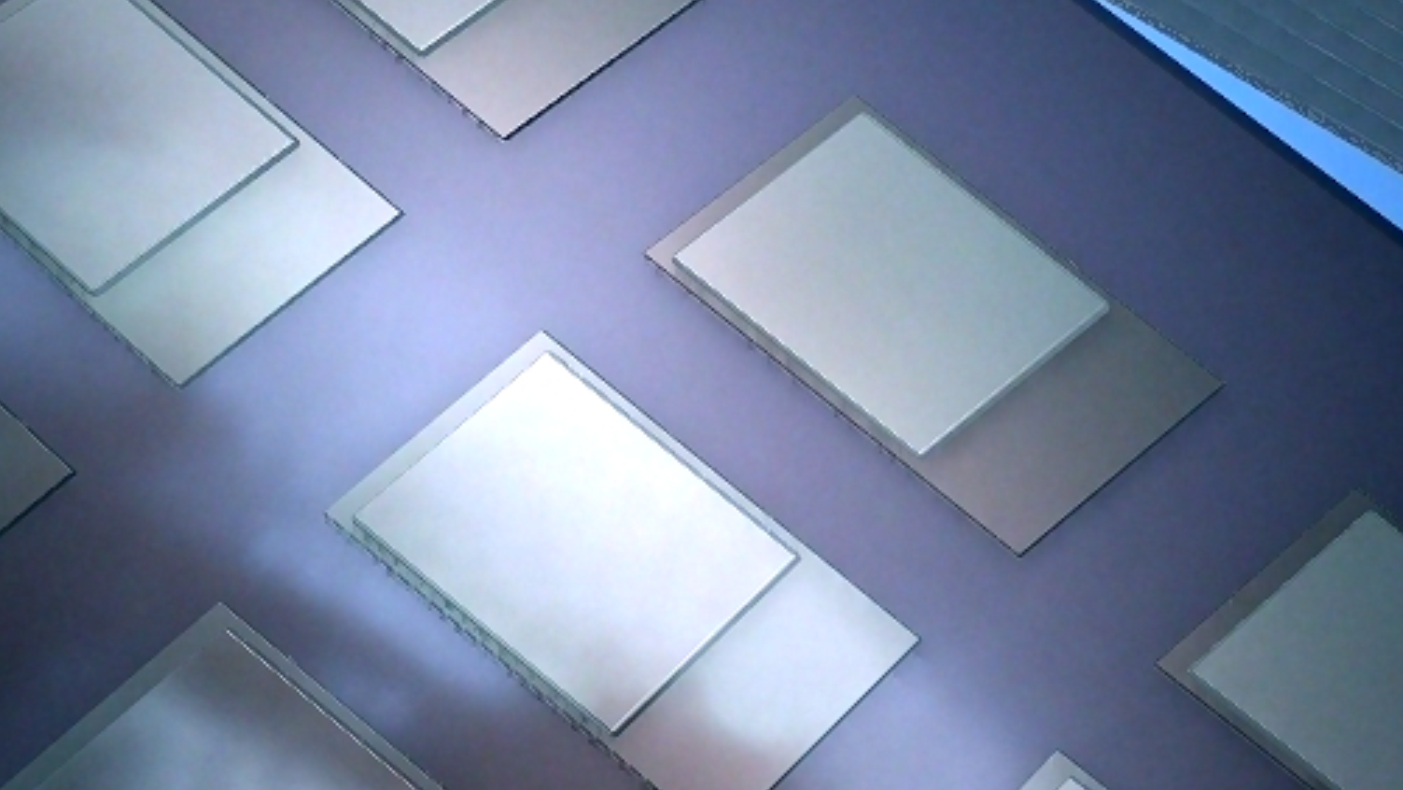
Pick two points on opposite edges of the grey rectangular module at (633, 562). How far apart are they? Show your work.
Physical span ≈ 4.8 cm
Edge pixels: (530, 689), (712, 467)
Span in pixels = √((712 - 530)² + (689 - 467)²) = 287 px
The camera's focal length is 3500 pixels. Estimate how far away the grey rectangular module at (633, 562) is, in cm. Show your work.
Distance from the camera = focal length × physical span / span in pixels = 3500 × 4.8 / 287 = 58.5 cm
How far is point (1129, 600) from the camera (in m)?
0.55
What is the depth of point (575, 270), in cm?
59.2
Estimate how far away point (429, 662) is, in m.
0.55
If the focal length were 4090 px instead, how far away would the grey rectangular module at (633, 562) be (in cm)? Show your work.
Distance from the camera = focal length × physical span / span in pixels = 4090 × 4.8 / 287 = 68.4 cm
